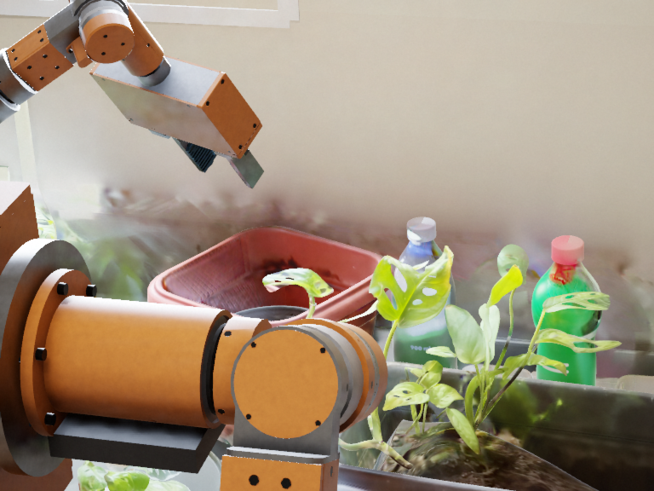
I'd like to know how much farther the spot at pixel x=112, y=24 is than the spot at pixel x=232, y=320 from where the camera is.
[A] 0.18 meters [B] 0.08 meters [C] 0.37 meters
C

I need the actual distance from the spot at pixel x=232, y=320 to the grey rectangular planter @ x=408, y=440, not the on-screen one.
[A] 0.14 meters [B] 0.29 meters [C] 0.61 meters
C

Which is the more faraway one, the spot at pixel x=84, y=36 or the spot at pixel x=250, y=259?
[A] the spot at pixel x=84, y=36 [B] the spot at pixel x=250, y=259
B

i need the depth for the grey rectangular planter @ x=408, y=440
[A] 1.77 meters [B] 1.16 meters [C] 2.69 meters [D] 0.76 meters
A

what depth is the spot at pixel x=332, y=351 at
[A] 2.16 meters [B] 1.12 meters [C] 0.58 meters [D] 4.14 meters
B

Who's closer to the camera, the spot at pixel x=148, y=472 or the spot at pixel x=106, y=403?
[A] the spot at pixel x=148, y=472 [B] the spot at pixel x=106, y=403
B

